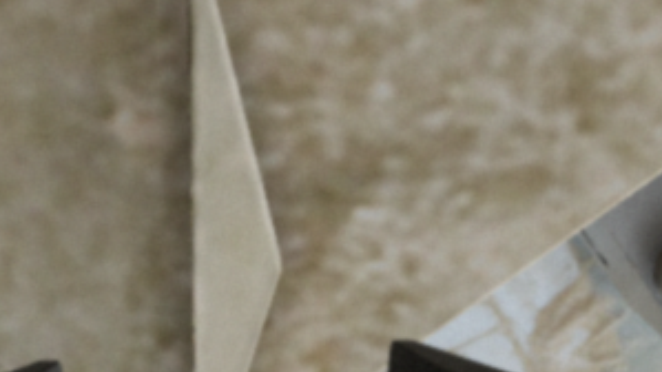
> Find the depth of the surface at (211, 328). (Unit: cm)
About 12.1 cm
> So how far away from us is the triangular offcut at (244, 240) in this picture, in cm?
About 11.7 cm
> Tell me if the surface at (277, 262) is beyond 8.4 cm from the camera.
Yes
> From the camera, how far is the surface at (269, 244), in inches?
About 4.6 in
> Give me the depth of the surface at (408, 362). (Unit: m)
About 0.084 m
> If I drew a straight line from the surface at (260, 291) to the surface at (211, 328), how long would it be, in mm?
About 10 mm
